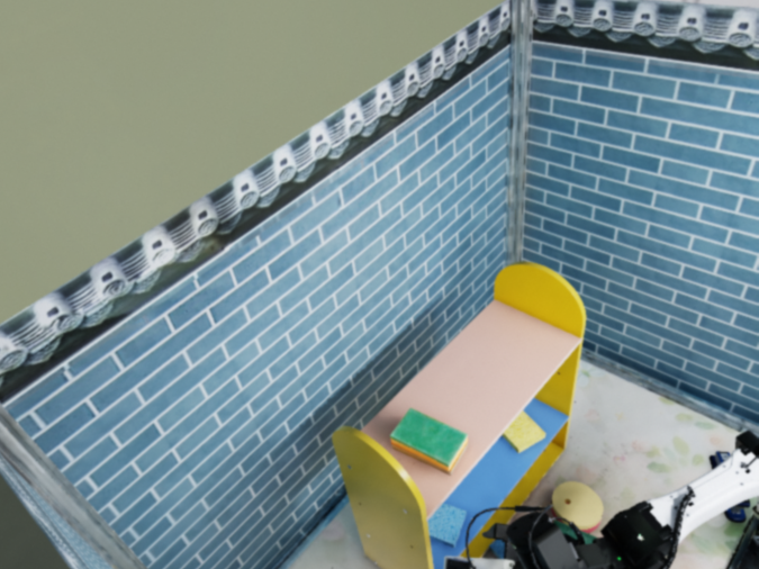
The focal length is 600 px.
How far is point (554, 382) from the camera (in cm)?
132.9
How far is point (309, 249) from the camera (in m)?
1.054
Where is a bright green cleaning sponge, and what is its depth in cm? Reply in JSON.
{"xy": [437, 441], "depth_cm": 102.7}
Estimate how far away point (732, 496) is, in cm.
90.2
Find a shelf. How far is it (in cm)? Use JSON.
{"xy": [517, 348], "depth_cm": 120.0}
